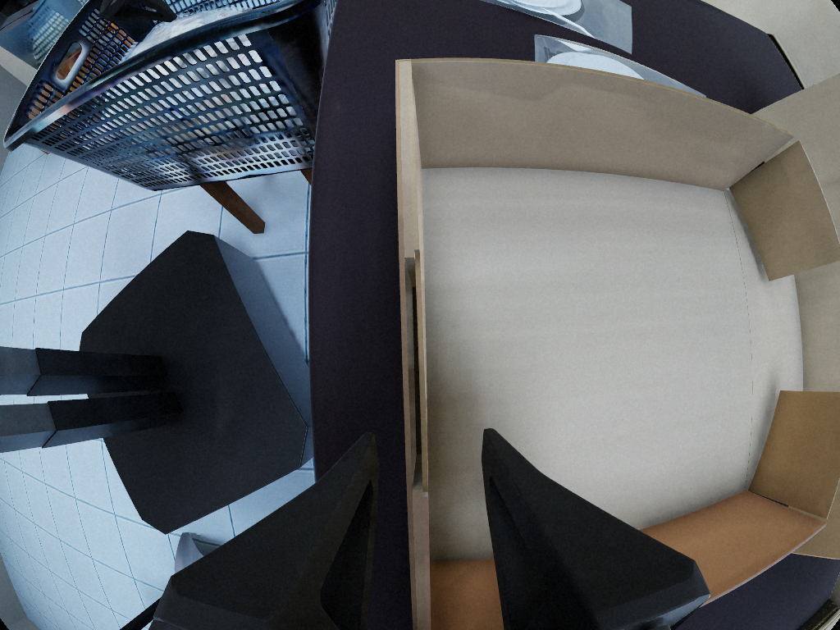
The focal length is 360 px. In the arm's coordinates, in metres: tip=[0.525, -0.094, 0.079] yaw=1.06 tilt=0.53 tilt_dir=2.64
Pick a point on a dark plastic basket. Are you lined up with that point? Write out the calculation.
Dark plastic basket: at (278, 44)
Spot straight below the gripper: (429, 420)
Offset right in the picture ≈ -0.130 m
Offset up in the picture ≈ 0.317 m
Picture right, in the arm's axes = (cos(yaw), sin(yaw)) = (cos(1.06), sin(1.06)) = (0.489, 0.872)
Picture up, in the arm's axes = (-sin(yaw), cos(yaw)) = (-0.872, 0.489)
Move = offset right × picture right + offset up × picture up = -0.130 × (0.489, 0.872) + 0.317 × (-0.872, 0.489) = (-0.340, 0.042) m
Goal = tip + move = (0.525, -0.094) + (-0.340, 0.042) = (0.185, -0.052) m
Length of the move = √((-0.340)² + 0.042²) = 0.343 m
Lined up (within 0.02 m)? 0.343 ≥ 0.02, so no
